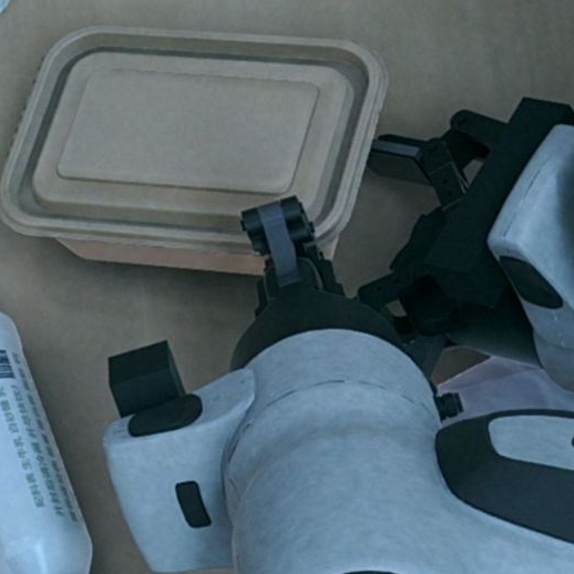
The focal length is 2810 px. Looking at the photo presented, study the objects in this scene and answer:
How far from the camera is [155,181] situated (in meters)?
1.314

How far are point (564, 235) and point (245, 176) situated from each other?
7.81 inches

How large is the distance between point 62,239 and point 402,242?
0.164m

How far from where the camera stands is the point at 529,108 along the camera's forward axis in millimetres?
1203

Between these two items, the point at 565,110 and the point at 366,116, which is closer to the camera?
the point at 565,110

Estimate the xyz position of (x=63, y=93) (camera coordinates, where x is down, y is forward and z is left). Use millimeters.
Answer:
(-94, 1361, 108)

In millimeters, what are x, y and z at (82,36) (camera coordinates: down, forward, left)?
(-123, 1378, 100)

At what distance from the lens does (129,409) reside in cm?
111.5

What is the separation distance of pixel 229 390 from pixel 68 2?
1.387 ft

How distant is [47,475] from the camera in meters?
1.284

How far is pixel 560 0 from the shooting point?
4.617 feet

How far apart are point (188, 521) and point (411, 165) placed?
28.6 cm

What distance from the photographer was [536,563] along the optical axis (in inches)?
38.86

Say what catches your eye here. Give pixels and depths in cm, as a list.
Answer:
- white bottle (39, 533): 126.3 cm

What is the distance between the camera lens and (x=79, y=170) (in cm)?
132.8

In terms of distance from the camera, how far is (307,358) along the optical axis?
1.084m

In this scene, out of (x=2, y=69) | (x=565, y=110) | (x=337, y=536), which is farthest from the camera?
(x=2, y=69)

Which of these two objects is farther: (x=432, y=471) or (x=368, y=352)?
(x=368, y=352)
